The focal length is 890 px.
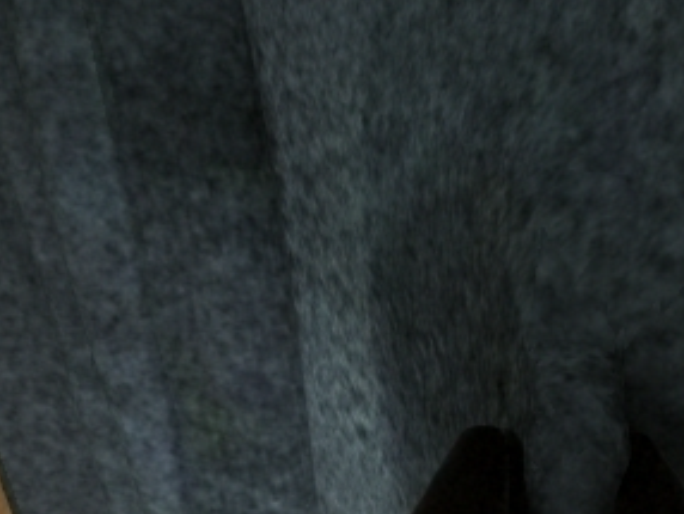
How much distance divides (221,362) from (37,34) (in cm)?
5.6

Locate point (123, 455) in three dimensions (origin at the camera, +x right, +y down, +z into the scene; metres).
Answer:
(-0.036, 0.034, 0.165)

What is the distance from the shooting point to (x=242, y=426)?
15.3 centimetres

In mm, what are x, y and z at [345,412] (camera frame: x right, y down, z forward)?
(1, 23, 139)

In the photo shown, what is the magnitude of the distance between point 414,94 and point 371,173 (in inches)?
0.58

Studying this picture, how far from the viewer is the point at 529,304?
0.246 ft

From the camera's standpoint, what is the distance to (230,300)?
5.71 inches

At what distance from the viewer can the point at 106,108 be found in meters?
0.136

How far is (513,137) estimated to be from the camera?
0.268 ft

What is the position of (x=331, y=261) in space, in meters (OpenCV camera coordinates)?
(-0.001, 0.001, 0.127)

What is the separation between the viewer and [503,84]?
0.084m

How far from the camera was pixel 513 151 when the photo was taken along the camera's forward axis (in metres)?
0.081

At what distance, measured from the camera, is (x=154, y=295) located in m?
0.147

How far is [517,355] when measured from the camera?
77mm

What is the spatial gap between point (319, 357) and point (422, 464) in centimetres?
2.9
